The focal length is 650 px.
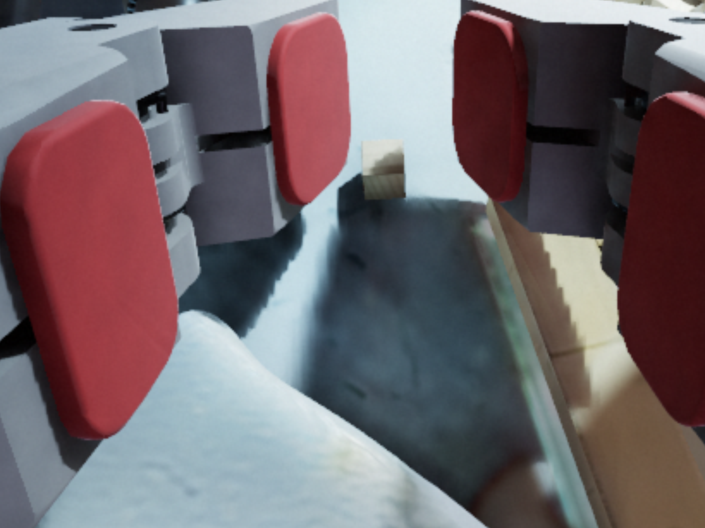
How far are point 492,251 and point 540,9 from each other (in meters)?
0.059

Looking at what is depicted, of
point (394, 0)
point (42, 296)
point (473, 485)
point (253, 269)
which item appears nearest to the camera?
point (42, 296)

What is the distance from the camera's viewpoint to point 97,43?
75mm

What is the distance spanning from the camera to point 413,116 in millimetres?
167

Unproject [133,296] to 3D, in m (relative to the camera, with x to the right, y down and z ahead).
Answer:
(-0.022, 0.003, 0.070)

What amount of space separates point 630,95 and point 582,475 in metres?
0.071

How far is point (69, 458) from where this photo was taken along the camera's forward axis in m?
0.065

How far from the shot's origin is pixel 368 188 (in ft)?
0.493

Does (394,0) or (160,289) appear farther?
(394,0)

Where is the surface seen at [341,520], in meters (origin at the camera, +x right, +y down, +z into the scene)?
(-0.001, 0.037, 0.100)

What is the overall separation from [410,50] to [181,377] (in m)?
0.114

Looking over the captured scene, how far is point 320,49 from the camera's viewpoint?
112 mm

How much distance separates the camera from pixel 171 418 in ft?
0.345

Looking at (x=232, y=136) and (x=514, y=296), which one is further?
(x=514, y=296)

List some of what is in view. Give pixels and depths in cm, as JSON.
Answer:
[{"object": "loose wooden block", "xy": [384, 159], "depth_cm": 14.8}]

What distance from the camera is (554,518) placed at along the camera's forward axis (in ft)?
0.392

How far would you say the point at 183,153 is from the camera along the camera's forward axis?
9.9 centimetres

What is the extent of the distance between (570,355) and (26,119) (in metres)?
0.102
